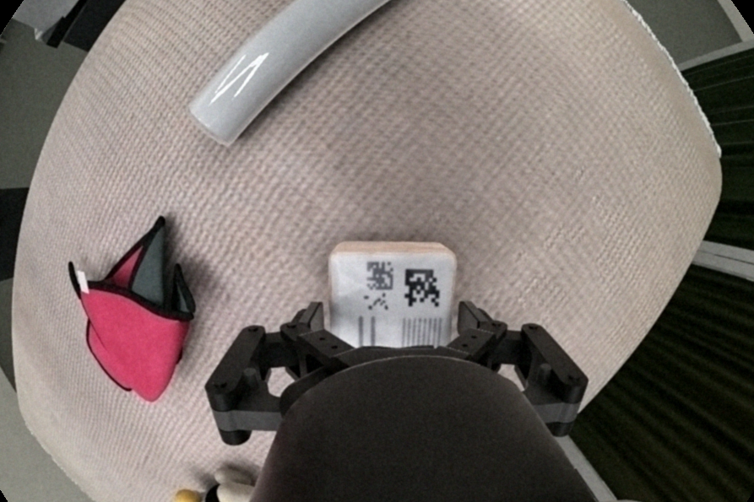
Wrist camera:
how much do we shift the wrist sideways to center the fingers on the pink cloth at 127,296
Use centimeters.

Estimate: 22.2 centimeters left.

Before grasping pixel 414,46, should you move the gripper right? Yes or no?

yes

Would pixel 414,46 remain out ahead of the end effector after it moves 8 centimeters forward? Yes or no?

no

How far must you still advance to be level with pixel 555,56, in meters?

Pixel 555,56: 0.040 meters.

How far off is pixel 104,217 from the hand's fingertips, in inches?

My estimate: 11.8 inches.

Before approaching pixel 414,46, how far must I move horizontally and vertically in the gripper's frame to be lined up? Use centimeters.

Move 2.0 centimeters right and 19.6 centimeters up.

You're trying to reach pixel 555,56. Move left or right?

The answer is right.

